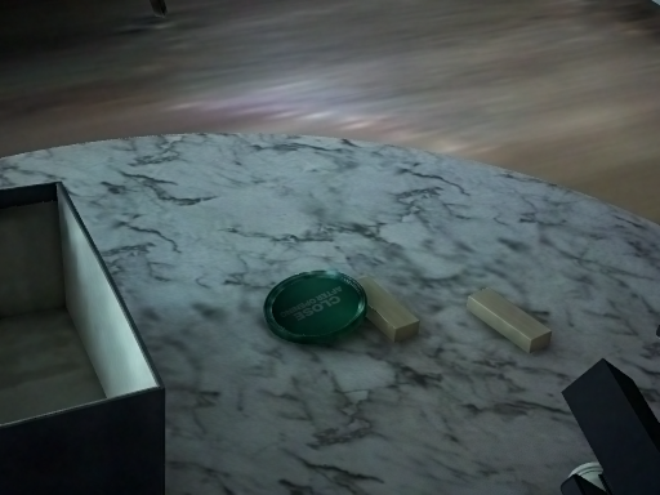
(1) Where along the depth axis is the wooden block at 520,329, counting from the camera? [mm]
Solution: 1014 millimetres
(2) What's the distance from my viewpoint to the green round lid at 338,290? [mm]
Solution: 1043 millimetres
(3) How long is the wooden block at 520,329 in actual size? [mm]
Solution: 77 millimetres
